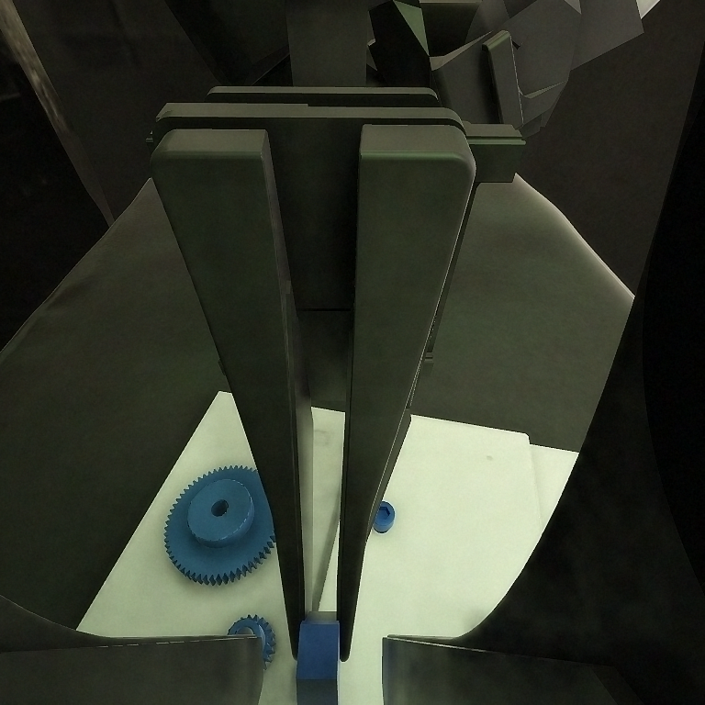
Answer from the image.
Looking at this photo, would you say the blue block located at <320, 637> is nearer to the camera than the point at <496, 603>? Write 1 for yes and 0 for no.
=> 1
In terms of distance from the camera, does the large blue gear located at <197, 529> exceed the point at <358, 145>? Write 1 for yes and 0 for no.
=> 1
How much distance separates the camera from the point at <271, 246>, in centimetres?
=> About 7.5 cm
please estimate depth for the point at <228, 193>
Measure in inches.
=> About 2.7 in
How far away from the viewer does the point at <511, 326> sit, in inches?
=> About 13.9 in
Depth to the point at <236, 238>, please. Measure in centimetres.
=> About 7.5 cm
